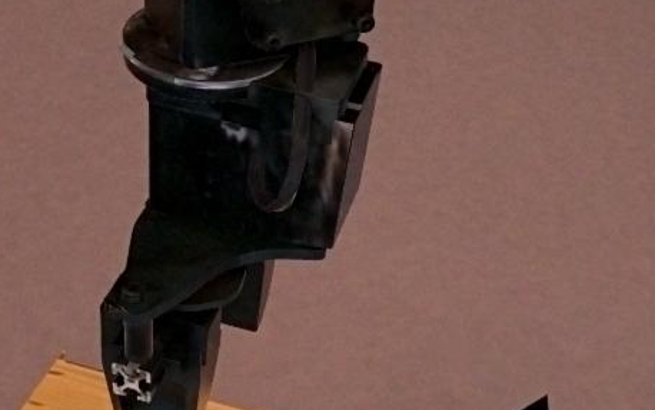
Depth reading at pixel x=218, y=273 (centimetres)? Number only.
29.7
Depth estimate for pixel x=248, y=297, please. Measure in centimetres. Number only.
36.3
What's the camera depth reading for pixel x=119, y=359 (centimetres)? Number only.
29.3
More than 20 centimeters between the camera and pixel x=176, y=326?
Yes.
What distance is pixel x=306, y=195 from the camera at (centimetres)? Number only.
29.3
